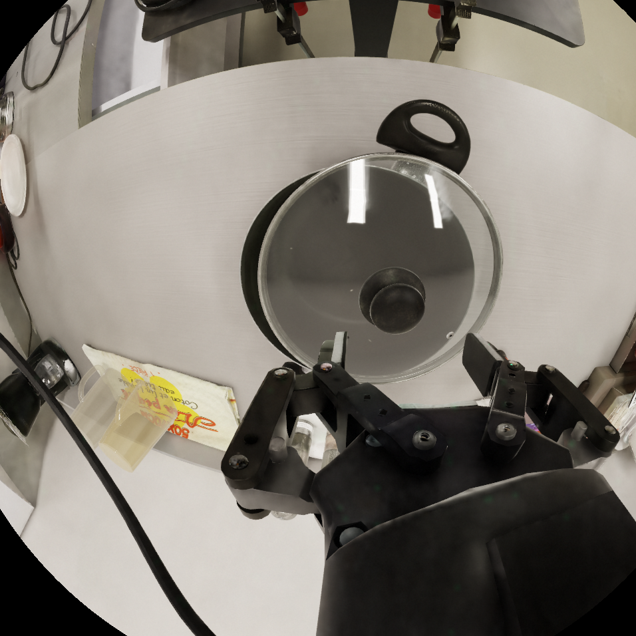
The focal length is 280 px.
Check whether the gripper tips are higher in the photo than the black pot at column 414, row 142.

No.

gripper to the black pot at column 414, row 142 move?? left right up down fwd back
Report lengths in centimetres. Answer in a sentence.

To land the fingertips on the black pot at column 414, row 142, translate the gripper 1.6 centimetres to the right, 13.6 centimetres up and 7.9 centimetres forward.

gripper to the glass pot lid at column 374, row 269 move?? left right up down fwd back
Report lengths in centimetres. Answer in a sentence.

To land the fingertips on the glass pot lid at column 374, row 269, translate the gripper 1.6 centimetres to the left, 2.9 centimetres up and 7.2 centimetres forward.

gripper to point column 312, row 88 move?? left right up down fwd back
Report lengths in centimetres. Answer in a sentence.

To land the fingertips on point column 312, row 88, translate the gripper 8.3 centimetres to the left, 23.1 centimetres up and 17.3 centimetres forward.

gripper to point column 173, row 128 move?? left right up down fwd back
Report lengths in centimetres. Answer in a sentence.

To land the fingertips on point column 173, row 128, translate the gripper 28.4 centimetres to the left, 21.2 centimetres up and 18.4 centimetres forward.

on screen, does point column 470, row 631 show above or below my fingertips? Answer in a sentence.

Point column 470, row 631 appears below the fingertips in the shot.

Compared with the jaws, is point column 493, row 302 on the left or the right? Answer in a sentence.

To grasp point column 493, row 302, the jaws have to slide right.

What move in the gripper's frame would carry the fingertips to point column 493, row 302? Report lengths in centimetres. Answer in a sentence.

Measured from the fingertips in the tool frame, point column 493, row 302 lies 11.8 centimetres to the right, 1.1 centimetres down and 10.8 centimetres forward.

